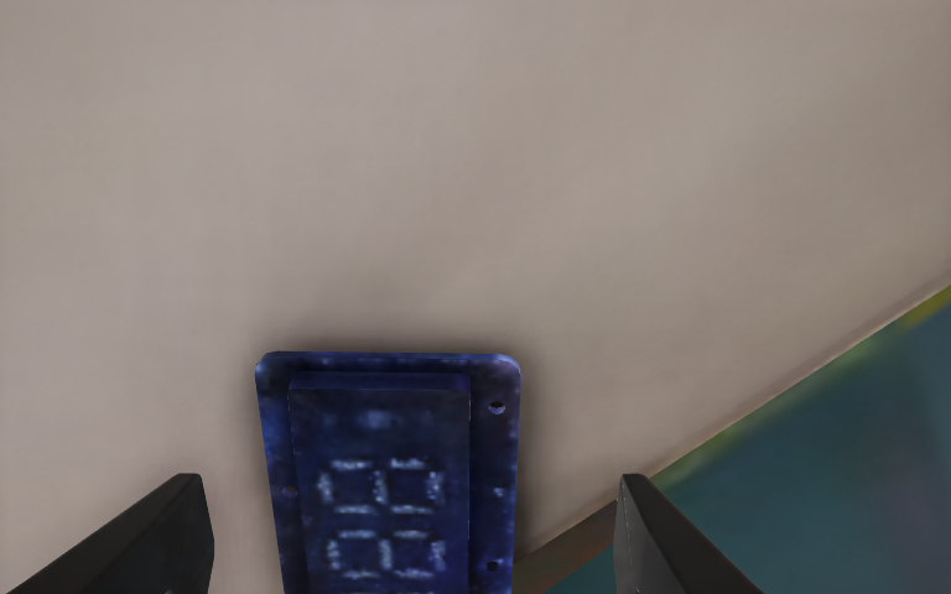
Q: As viewed from the wrist camera, by how much is the spot at (666, 214) above or below the gripper's line?
A: 3.9 centimeters up
Q: Homework: given the wrist camera view, must the robot's hand move up or down to point directly at the spot at (102, 48)?
A: up
Q: In the wrist camera image, what side-to-side and up-down translation aligns the tool tip with the spot at (84, 172)?
A: 3.7 centimeters to the left; 4.4 centimeters up
Q: left or right of the jaws: the spot at (666, 214)
A: right
